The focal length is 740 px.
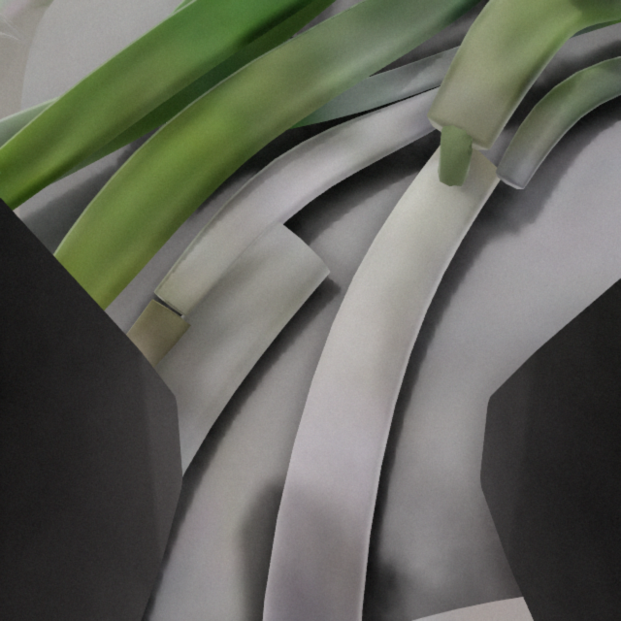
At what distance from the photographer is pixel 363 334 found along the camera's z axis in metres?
0.099

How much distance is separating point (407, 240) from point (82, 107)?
0.054 meters

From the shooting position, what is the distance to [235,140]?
109 millimetres

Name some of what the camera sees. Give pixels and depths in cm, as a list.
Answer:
- long green onion [515, 33]: 9.9 cm

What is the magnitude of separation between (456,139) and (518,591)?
0.188 feet

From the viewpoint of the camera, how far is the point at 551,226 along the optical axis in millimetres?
112

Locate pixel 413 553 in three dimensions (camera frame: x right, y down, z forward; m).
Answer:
(0.013, 0.031, 0.095)

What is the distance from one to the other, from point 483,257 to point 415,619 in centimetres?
5.3

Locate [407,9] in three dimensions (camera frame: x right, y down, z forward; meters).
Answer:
(0.015, -0.046, 0.112)

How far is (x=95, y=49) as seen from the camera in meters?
0.159

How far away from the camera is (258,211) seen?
11.3cm

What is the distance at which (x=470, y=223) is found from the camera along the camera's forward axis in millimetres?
108

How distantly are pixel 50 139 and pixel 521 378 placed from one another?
82mm

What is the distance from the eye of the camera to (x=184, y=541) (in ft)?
0.340

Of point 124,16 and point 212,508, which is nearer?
point 212,508

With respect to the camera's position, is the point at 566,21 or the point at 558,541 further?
the point at 566,21

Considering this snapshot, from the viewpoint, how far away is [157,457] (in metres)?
0.073

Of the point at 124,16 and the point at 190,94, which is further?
the point at 124,16
